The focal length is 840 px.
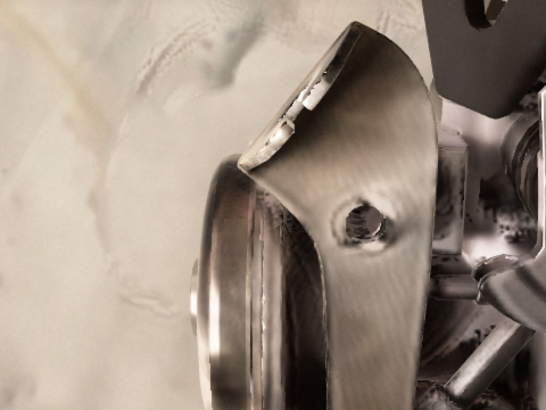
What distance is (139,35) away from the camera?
0.204m

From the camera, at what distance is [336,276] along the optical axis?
0.124 metres

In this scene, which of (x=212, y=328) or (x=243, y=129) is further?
(x=243, y=129)

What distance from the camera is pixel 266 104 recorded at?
20.8cm

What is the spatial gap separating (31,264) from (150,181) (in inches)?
1.35

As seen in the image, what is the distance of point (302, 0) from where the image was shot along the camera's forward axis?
0.210 metres

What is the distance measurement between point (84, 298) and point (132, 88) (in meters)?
0.052

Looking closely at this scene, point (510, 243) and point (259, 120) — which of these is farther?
point (259, 120)

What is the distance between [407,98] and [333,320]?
3.5 cm

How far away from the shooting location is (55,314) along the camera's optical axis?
0.657 ft

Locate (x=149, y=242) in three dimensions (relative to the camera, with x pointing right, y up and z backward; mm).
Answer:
(-30, -9, -204)

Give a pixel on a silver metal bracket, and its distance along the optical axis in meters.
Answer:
(383, 133), 0.118 meters

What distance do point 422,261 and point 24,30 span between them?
4.80 inches

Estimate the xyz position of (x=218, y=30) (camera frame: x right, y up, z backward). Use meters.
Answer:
(-0.013, 0.043, -0.207)

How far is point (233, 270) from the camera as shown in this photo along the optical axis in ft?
0.479

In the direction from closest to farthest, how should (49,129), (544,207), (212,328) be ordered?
1. (544,207)
2. (212,328)
3. (49,129)

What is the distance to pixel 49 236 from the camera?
0.656 ft

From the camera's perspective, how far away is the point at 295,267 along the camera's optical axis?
5.73 inches
